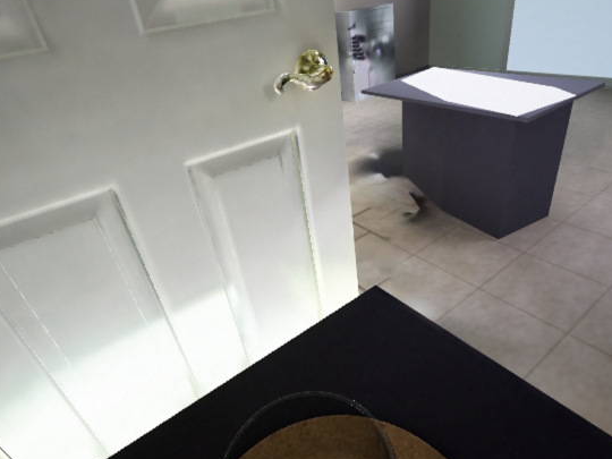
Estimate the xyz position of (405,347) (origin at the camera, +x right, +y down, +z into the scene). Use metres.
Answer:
(0.088, 0.104, 0.342)

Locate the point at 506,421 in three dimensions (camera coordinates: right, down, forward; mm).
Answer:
(143, 136, 274)

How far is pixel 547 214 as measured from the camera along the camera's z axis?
1766mm

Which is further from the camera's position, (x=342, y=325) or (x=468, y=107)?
(x=468, y=107)

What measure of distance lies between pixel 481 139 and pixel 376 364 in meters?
1.482

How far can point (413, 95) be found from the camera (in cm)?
180.7

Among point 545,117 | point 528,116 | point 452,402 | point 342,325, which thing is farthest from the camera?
point 545,117

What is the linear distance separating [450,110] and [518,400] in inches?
62.54

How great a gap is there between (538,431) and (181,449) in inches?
10.04

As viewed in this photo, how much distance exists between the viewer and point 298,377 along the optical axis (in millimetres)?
331

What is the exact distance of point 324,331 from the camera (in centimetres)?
37.2

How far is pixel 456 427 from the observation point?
0.902 feet

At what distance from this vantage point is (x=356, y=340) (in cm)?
35.7

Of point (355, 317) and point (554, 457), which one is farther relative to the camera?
point (355, 317)

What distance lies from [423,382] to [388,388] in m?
0.028

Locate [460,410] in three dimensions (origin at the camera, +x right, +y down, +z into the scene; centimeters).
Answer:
(11.5, 13.4, 28.5)

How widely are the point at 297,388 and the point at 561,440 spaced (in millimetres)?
191

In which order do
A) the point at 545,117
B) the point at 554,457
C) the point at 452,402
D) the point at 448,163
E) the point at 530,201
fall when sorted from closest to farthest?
the point at 554,457 → the point at 452,402 → the point at 545,117 → the point at 530,201 → the point at 448,163

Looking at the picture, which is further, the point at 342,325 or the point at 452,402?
the point at 342,325

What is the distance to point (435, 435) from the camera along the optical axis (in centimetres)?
27.2

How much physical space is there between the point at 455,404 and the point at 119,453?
0.254 metres

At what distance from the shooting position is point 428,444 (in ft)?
0.879

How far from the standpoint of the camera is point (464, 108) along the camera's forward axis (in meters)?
1.561
